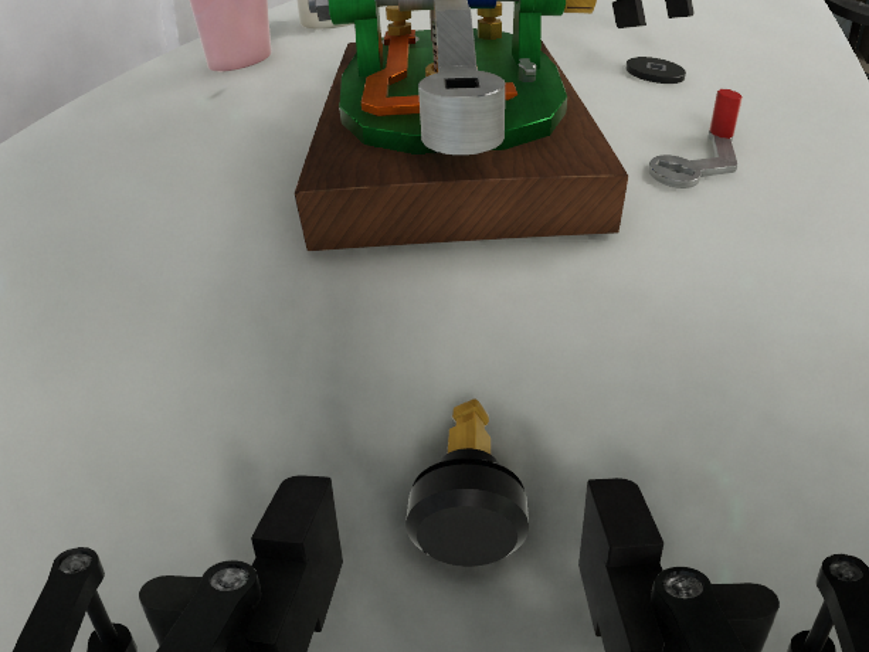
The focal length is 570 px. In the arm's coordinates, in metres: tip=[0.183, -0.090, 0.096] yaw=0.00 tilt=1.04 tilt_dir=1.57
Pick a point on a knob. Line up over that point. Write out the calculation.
Knob: pixel (444, 513)
Where the gripper would land: (464, 606)
Offset right in the picture ~ -0.004 m
Offset up in the picture ~ 0.013 m
Picture right, in the arm's axes = (cos(yaw), sin(yaw)) = (cos(0.00), sin(0.00)) = (1.000, 0.000)
Picture up, in the arm's axes = (-sin(yaw), cos(yaw)) = (0.000, 1.000)
Move = offset right * picture right + offset up * picture up = -0.004 * (1.000, 0.000) + 0.013 * (0.000, 1.000) = (-0.004, 0.013) m
New position = tip + move = (0.183, -0.090) + (-0.004, 0.013) = (0.179, -0.077) m
Length of the move = sqrt((-0.004)**2 + 0.013**2) = 0.014 m
Lined up already (within 0.02 m)? 0.014 < 0.02, so yes
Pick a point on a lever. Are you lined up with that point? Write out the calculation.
Lever: pixel (460, 94)
Where the gripper would land: (464, 606)
Offset right in the picture ~ -0.001 m
Offset up in the picture ~ 0.102 m
Picture right, in the arm's axes = (cos(yaw), sin(yaw)) = (cos(0.00), sin(0.00)) = (1.000, 0.000)
Picture up, in the arm's axes = (-sin(yaw), cos(yaw)) = (0.000, 1.000)
Move = offset right * picture right + offset up * picture up = -0.001 * (1.000, 0.000) + 0.102 * (0.000, 1.000) = (-0.001, 0.102) m
New position = tip + move = (0.183, -0.090) + (-0.001, 0.102) = (0.182, 0.012) m
Length of the move = sqrt((-0.001)**2 + 0.102**2) = 0.102 m
Lined up (within 0.02 m)? 0.102 >= 0.02, so no
